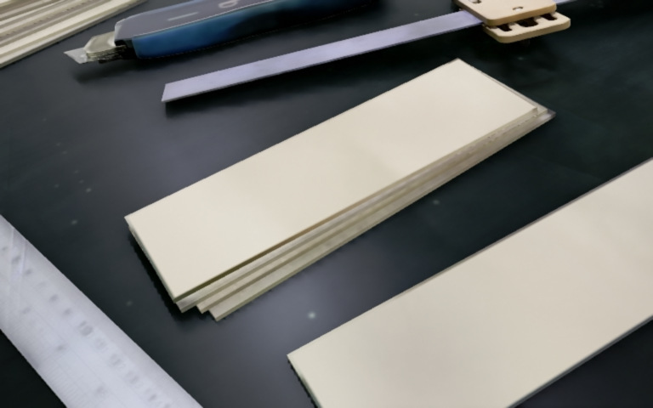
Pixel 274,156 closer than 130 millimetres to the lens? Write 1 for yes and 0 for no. 0
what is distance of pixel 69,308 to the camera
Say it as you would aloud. Two hundred thirty-five millimetres
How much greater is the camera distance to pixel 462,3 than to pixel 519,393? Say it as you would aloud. One hundred fifty-one millimetres
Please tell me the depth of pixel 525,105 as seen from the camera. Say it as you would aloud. Two hundred seventy-five millimetres
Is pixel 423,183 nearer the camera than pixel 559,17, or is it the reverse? Pixel 423,183
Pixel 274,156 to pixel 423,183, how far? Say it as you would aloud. Sixty-two millimetres
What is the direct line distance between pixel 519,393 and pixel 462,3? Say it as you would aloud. Two hundred eighteen millimetres
